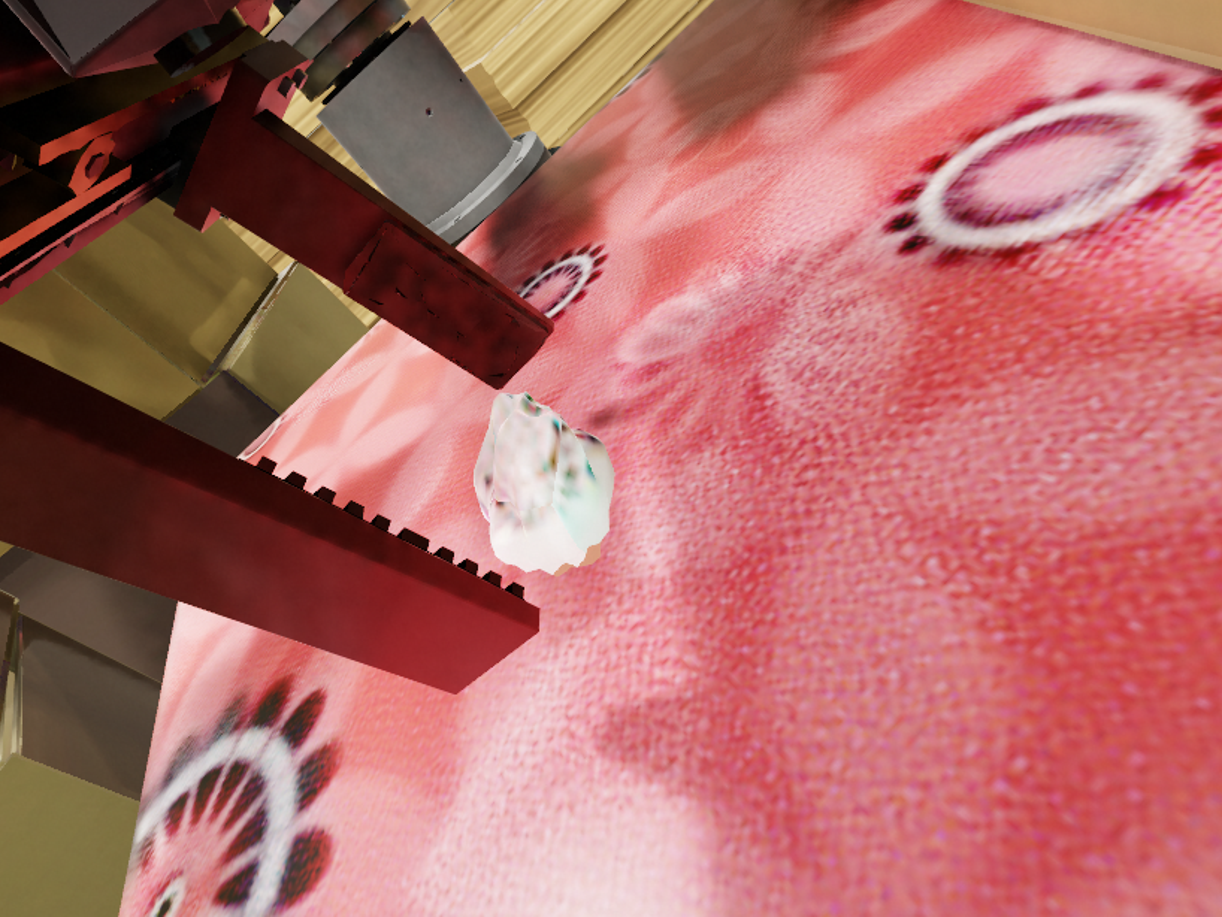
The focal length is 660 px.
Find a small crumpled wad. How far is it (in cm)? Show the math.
Position in the image: (546, 499)
Edge pixels: (533, 570), (551, 410)
Size in pixels = √((551 - 533)² + (570 - 410)²) = 161 px
True size ≈ 3.2 cm
Depth = focal length · true size / size in pixels = 660 · 3.2 / 161 = 13.1 cm
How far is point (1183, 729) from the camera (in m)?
0.065
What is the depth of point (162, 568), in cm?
8.0
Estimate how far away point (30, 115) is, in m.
0.082
